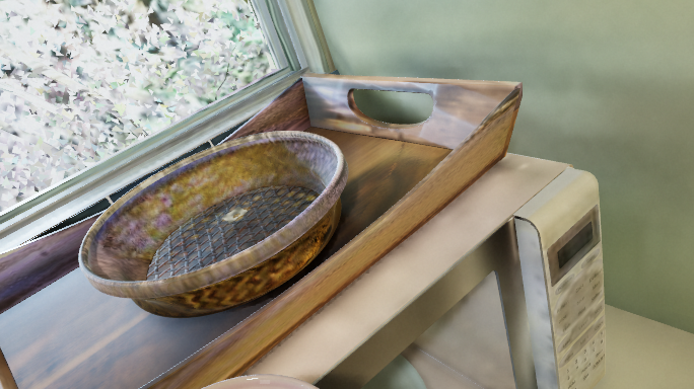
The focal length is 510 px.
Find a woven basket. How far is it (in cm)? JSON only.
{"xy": [136, 243], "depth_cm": 51.2}
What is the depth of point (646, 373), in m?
0.616
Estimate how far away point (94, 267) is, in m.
0.446
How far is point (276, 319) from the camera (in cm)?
35.7
